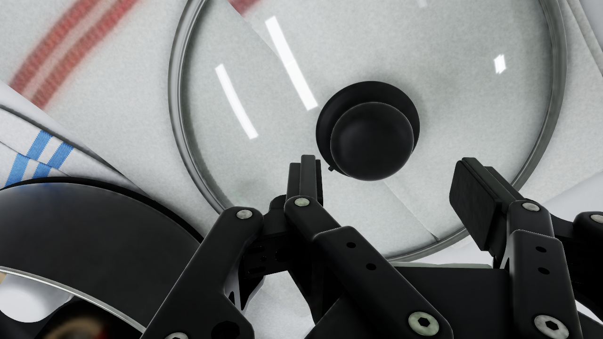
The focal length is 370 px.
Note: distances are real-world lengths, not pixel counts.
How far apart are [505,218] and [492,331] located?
0.057 m

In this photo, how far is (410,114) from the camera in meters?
0.204

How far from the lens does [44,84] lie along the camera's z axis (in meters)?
0.238

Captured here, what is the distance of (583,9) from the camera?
0.218 m

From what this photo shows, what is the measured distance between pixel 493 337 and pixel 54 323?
1.101 feet

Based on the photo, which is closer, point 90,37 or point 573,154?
point 90,37

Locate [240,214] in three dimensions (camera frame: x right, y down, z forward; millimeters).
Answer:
(-19, 14, 115)

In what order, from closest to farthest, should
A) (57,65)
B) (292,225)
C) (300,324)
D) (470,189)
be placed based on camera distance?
1. (292,225)
2. (470,189)
3. (57,65)
4. (300,324)

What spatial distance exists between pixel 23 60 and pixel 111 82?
0.180ft

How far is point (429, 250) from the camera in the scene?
0.911ft

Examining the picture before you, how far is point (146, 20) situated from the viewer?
219 mm

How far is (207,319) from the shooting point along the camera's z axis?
79mm

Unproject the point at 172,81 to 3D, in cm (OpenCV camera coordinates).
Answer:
(-7.9, -5.4, 22.6)

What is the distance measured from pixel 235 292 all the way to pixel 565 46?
9.02 inches

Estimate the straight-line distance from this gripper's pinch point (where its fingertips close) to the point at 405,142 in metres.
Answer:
0.029

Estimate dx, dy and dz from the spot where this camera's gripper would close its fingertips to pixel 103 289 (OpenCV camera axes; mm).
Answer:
(-141, 61, 20)

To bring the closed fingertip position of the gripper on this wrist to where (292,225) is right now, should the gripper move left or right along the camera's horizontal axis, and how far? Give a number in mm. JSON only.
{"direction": "left", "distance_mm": 41}

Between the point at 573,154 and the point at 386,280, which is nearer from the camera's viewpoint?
the point at 386,280

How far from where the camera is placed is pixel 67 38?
8.84 inches

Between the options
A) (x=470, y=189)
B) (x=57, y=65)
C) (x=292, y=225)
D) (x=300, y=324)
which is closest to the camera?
(x=292, y=225)

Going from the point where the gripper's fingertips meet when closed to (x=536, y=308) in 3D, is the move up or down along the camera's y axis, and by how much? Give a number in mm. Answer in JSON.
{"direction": "down", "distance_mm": 27}

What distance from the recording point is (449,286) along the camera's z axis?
92 mm

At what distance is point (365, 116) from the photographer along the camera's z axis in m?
0.185

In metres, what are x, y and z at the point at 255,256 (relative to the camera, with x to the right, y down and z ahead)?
(-0.014, 0.027, 0.116)

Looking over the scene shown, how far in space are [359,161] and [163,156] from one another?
142 mm

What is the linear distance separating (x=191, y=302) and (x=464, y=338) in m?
0.060

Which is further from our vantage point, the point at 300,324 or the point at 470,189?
the point at 300,324
